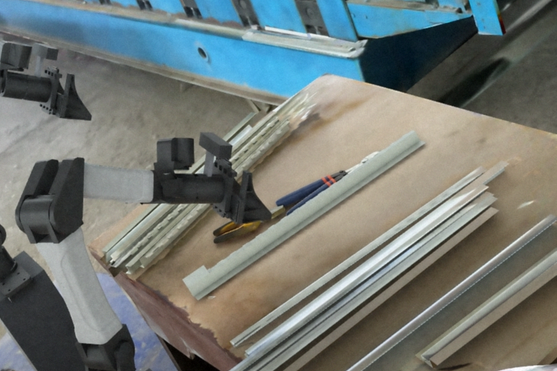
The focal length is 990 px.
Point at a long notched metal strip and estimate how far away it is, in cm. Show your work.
Position in the image: (359, 178)
Endpoints: (189, 290), (416, 133)
Apparent span = √((416 - 189)² + (290 - 133)²) = 276 px
Actual span ≈ 56.3 cm
Depth = focal length · actual span / apparent span = 990 · 56.3 / 276 = 201.9 cm
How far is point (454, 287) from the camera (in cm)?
161.5
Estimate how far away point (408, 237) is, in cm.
173.5
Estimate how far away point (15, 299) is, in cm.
219.8
